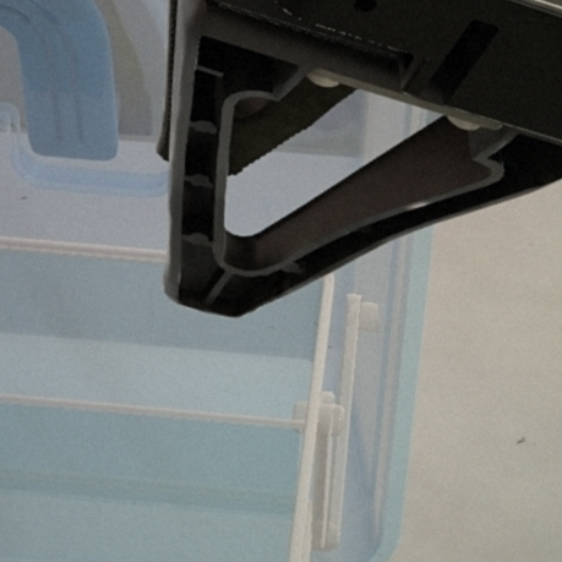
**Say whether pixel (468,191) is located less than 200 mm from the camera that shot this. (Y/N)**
N.

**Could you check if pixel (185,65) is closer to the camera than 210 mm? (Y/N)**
N.

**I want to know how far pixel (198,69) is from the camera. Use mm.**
Roughly 292 mm.

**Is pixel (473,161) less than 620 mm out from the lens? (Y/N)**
Y.

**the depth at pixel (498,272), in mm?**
Roughly 764 mm.

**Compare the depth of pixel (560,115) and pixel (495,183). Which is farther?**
Pixel (495,183).

